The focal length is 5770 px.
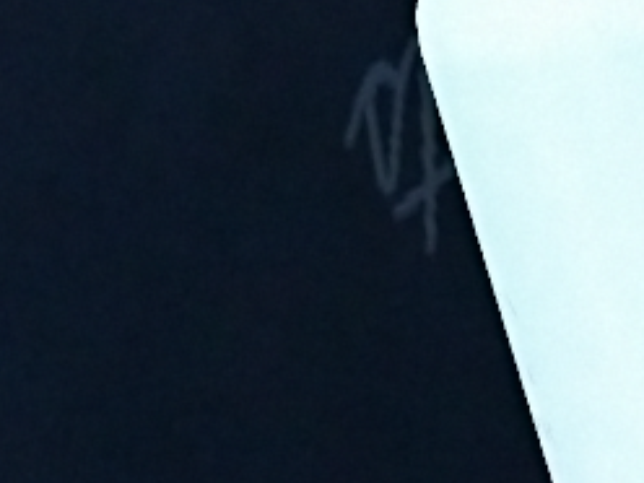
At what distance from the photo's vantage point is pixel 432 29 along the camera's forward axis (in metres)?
0.36

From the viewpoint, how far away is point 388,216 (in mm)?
465

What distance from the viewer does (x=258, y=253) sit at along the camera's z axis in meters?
0.46

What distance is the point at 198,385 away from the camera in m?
0.45

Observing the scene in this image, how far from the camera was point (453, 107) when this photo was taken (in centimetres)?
36.2

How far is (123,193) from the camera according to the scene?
44.7cm

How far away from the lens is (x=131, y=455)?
1.473 feet

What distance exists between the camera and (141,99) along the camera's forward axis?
0.45m

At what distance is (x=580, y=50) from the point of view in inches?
13.72

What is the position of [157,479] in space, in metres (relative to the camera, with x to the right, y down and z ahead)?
(-0.013, 0.019, 0.451)

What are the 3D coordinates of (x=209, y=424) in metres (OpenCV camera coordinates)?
(-0.009, 0.014, 0.454)

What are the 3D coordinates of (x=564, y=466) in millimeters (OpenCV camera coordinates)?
(15, 14, 366)
